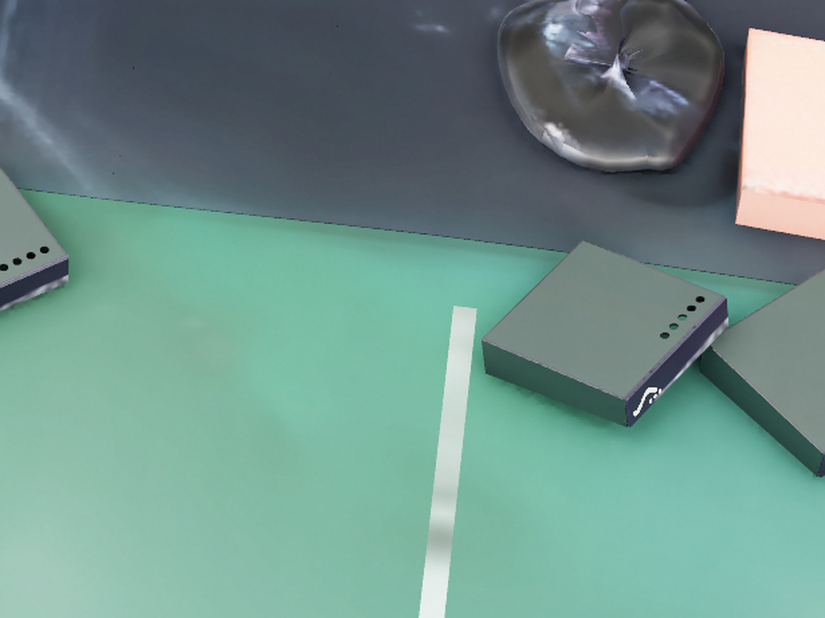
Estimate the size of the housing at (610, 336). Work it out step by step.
Physical span ≈ 11.2 cm
Edge pixels: (520, 300), (687, 367)
Span in the image = √((687 - 520)² + (367 - 300)²) = 180 px
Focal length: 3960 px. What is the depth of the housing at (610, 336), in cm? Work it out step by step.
Distance from the camera = focal length × physical span / span in the image = 3960 × 11.2 / 180 = 246.4 cm
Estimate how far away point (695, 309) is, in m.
2.419
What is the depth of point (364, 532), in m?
2.321
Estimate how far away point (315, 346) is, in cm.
241.1
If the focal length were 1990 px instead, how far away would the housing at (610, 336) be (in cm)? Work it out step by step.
Distance from the camera = focal length × physical span / span in the image = 1990 × 11.2 / 180 = 123.8 cm
